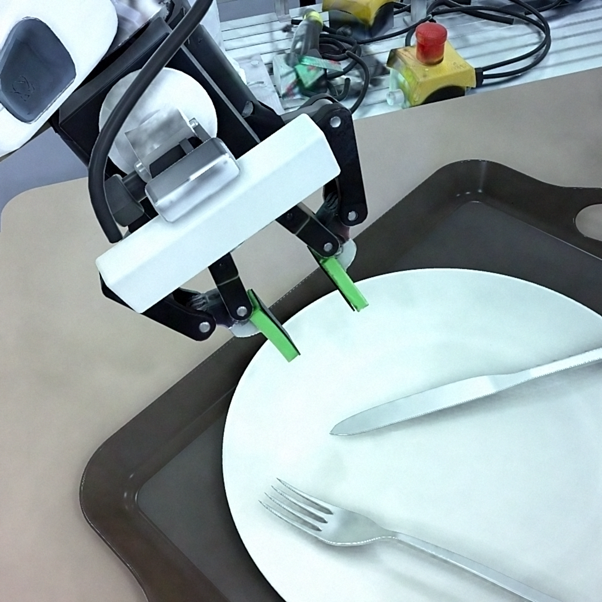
I'd like the distance from the camera to the silver fork located at (357, 525). Reply in plain English.
Answer:
It's roughly 0.385 m from the lens.
How far is the spot at pixel (488, 311) from me, looking through this camera? Reply in plain English.
Answer:
It's about 0.484 m away.
Given 0.3 m, is the spot at pixel (451, 313) nearer the camera than that? Answer yes or no.
Answer:
No.
Find out if the spot at pixel (345, 369) is farther than 0.22 m from the camera
Answer yes or no.
Answer:
Yes.
Is the spot at pixel (600, 599) nearer the camera than the spot at pixel (186, 107) is? Answer yes or no.
Answer:
No.
